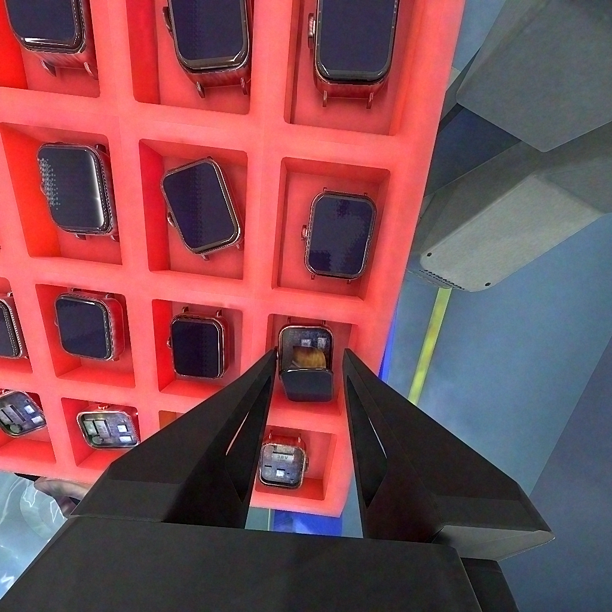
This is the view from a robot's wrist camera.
| closest to lens, the smartwatch component near (308,364) or the open watch case near (277,470) | The smartwatch component. |
| d(the open watch case near (277,470), the smartwatch component near (308,364)) | 4 in. |
| deeper of the surface at (427,60) and the surface at (470,166) | The surface at (470,166). |
| front-most of the surface at (109,36), the surface at (299,449) | The surface at (109,36). |
| the surface at (374,215) depth value | 4 in. |
| the surface at (109,36) to the surface at (470,166) straight line | 20 in. |
| camera depth of the surface at (90,266) | 4 in. |
